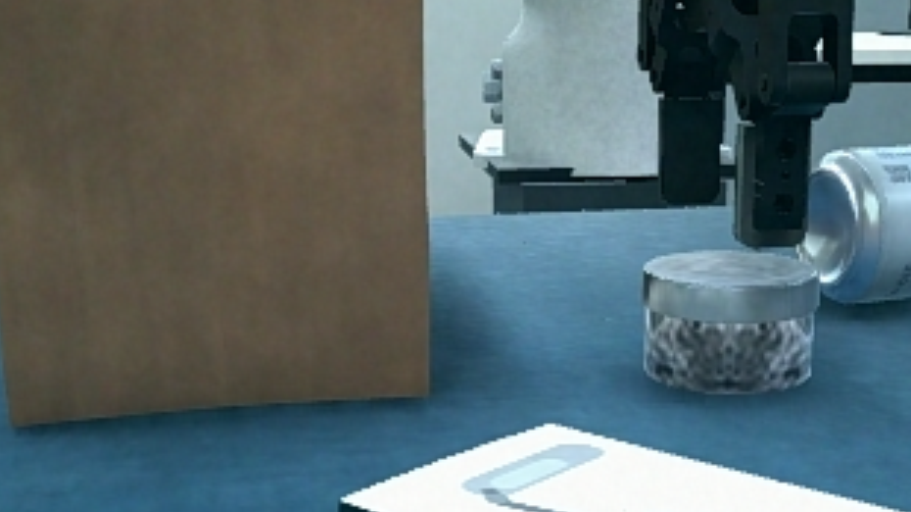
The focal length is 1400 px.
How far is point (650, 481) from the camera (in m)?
0.304
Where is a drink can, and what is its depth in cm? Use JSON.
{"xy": [865, 233], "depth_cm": 55.9}
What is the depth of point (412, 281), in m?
0.443
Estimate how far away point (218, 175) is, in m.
0.418
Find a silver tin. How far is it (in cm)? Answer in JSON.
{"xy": [683, 360], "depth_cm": 46.6}
